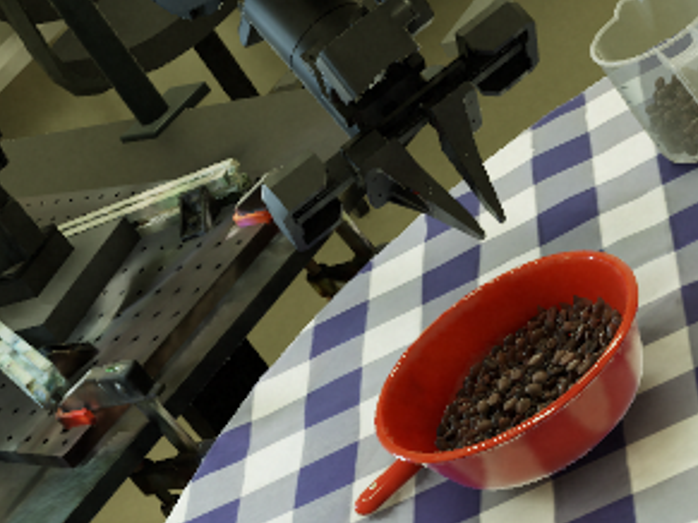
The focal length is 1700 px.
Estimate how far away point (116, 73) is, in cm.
154.8
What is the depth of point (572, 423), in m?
0.855
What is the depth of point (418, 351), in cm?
96.2
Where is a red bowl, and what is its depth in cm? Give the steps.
Position in the image: (437, 382)
Opposite edges: (400, 458), (637, 300)
Size in the image = √((637 - 400)² + (458 - 300)²) = 285 px
Actual size ≈ 14.6 cm
Distance = focal length · actual size / size in the image = 1700 · 14.6 / 285 = 87.1 cm
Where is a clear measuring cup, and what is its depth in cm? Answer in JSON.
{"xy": [670, 58], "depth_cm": 100.4}
